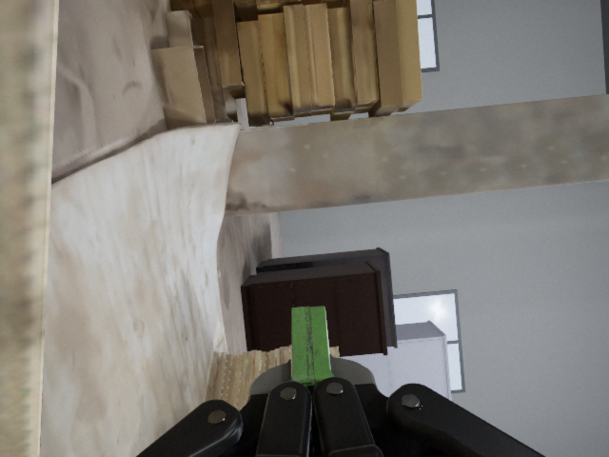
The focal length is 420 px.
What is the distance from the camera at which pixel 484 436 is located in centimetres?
9.5

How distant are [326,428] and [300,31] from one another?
4.706ft

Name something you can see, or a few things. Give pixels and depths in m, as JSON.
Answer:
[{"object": "box", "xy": [180, 97], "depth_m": 1.214}]

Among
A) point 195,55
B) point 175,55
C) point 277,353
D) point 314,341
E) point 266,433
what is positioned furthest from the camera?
point 277,353

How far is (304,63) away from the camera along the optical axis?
4.520 ft

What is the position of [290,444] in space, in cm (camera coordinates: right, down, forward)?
(-0.3, 5.0, 9.8)

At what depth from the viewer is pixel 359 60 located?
1.346 metres

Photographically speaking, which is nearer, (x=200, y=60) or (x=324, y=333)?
(x=324, y=333)

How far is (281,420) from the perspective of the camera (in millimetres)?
104

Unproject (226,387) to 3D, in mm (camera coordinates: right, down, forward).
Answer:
(-247, 507, 1344)

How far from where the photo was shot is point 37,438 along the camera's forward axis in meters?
0.170

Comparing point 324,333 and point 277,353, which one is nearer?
point 324,333

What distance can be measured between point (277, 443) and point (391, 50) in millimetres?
1399

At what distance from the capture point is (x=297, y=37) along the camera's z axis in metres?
1.365

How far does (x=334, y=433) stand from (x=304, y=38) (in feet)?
4.689

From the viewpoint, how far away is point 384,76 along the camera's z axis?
1.335 meters

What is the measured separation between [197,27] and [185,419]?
4.808ft

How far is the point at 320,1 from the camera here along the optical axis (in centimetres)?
149.2
